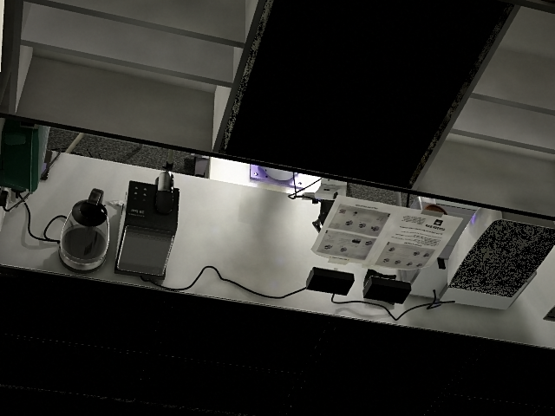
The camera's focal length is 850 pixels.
The water tank @ <147, 248> is at a depth of 283 centimeters.
The distance between the camera and the kettle jug @ <83, 242> comes out to 278 centimeters.
Comparing the point at <168, 169> and the black coffee machine @ <148, 198>, the smaller distance from the camera belongs to the black coffee machine @ <148, 198>.
